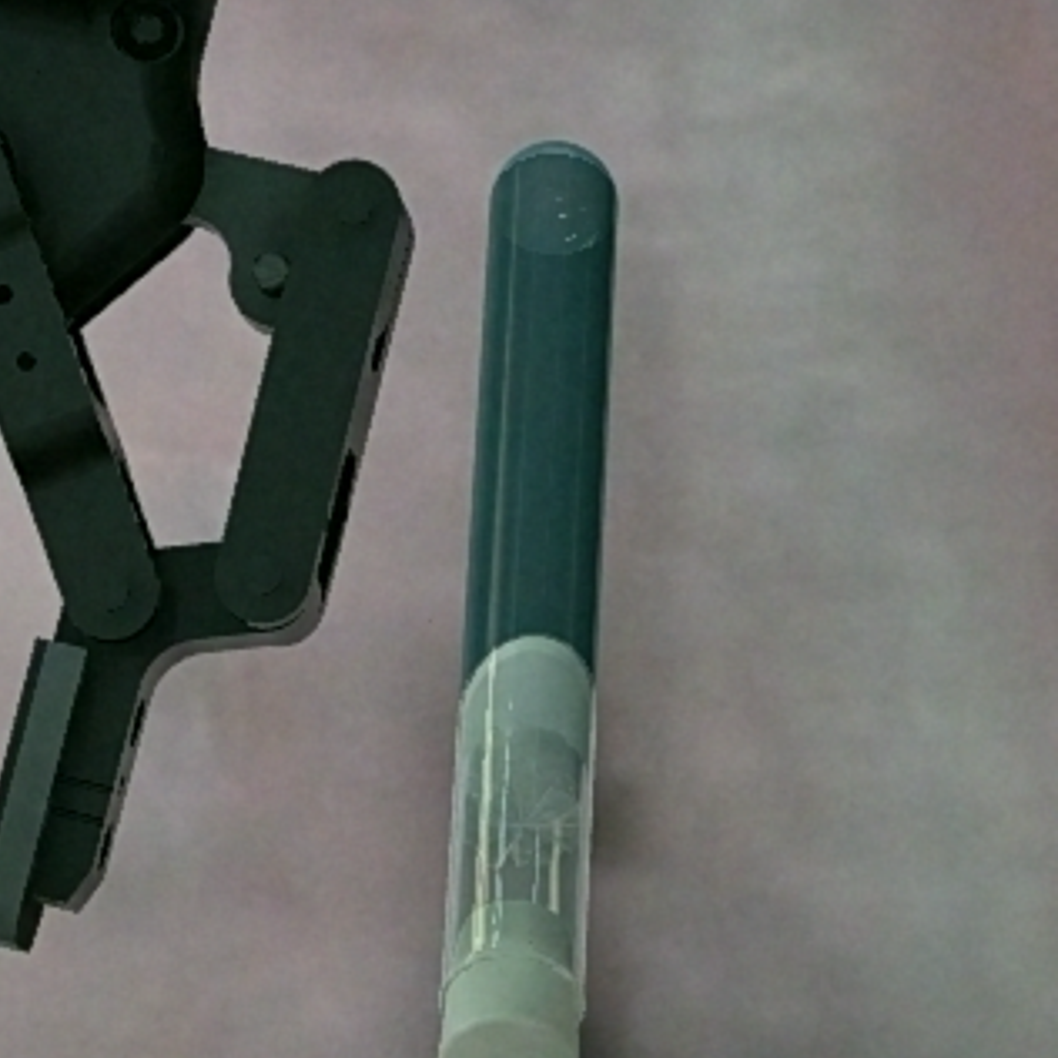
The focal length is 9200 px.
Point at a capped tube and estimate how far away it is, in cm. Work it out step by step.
Location: (510, 788)
Endpoints: (465, 577), (602, 583)
Apparent size = sqrt((602 - 465)**2 + (583 - 577)**2) = 137 px
True size ~ 2.0 cm
Depth = focal length * true size / apparent size = 9200 * 2.0 / 137 = 134.3 cm
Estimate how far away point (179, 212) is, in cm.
115.1
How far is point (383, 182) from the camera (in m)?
1.143
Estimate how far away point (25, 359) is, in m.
1.146
